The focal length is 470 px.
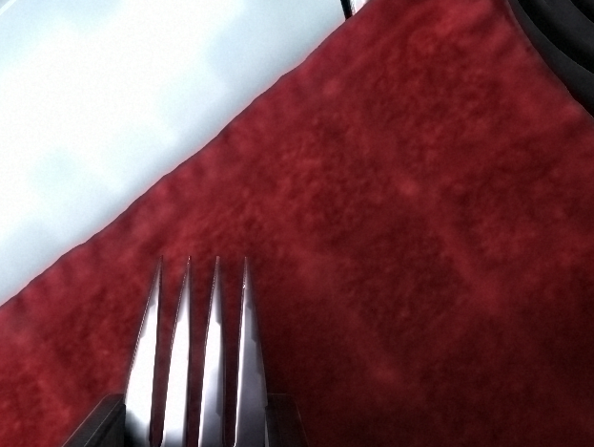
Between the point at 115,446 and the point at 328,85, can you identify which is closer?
the point at 115,446

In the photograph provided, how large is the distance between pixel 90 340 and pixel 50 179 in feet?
0.151

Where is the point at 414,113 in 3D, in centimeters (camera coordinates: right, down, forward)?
(3.1, -2.9, 12.8)

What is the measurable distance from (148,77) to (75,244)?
5.1cm

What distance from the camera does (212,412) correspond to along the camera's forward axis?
0.276ft

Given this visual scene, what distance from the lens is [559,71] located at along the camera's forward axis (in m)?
0.127

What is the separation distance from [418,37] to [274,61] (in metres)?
0.038

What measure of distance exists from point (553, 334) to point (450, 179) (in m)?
0.046

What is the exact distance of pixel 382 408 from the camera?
0.129 m

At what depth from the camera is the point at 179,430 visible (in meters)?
0.083

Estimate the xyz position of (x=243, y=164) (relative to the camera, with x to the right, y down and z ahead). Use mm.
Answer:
(-15, -16, 126)

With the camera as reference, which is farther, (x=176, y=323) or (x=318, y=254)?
(x=318, y=254)

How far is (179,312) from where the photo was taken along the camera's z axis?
0.294 feet

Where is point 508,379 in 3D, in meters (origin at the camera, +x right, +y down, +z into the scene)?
(0.053, 0.039, 0.131)

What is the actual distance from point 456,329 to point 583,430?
0.033m

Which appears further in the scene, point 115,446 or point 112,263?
point 112,263

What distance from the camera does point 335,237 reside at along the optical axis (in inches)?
5.03

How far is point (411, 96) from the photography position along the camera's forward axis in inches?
4.99

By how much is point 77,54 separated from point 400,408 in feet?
0.430

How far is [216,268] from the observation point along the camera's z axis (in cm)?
9.4

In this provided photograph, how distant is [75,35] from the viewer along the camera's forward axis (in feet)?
0.412
